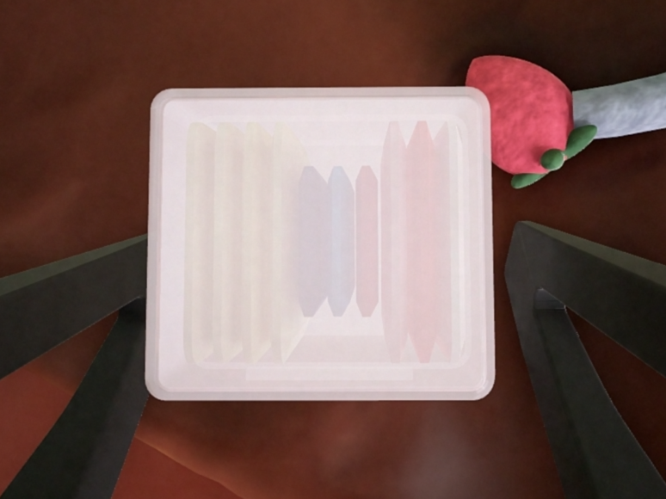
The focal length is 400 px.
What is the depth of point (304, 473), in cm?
9.1
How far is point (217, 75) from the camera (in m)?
0.099
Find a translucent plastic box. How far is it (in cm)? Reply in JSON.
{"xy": [341, 278], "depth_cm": 6.1}
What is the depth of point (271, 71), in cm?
9.9
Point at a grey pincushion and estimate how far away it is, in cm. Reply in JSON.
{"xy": [520, 145], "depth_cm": 8.3}
